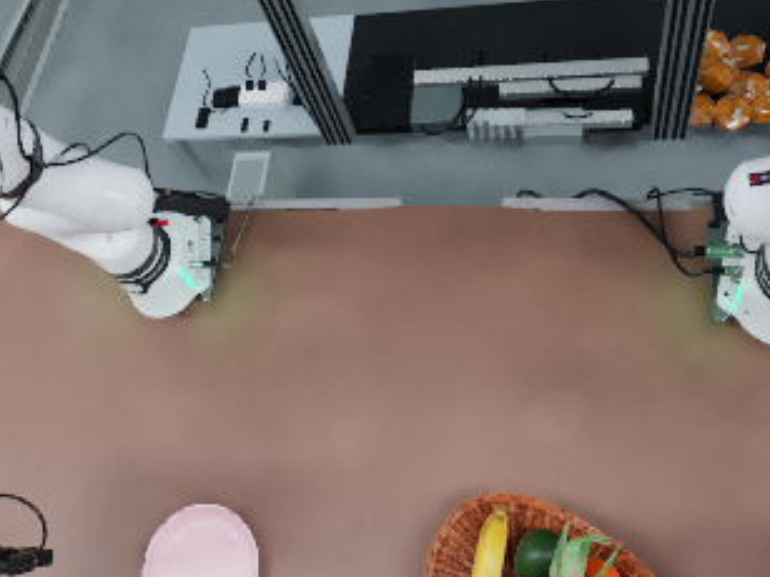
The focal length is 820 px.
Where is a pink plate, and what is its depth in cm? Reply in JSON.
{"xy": [199, 563], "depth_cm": 134.2}
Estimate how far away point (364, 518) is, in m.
1.309
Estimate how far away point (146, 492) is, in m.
1.428
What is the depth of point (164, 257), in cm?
146.5
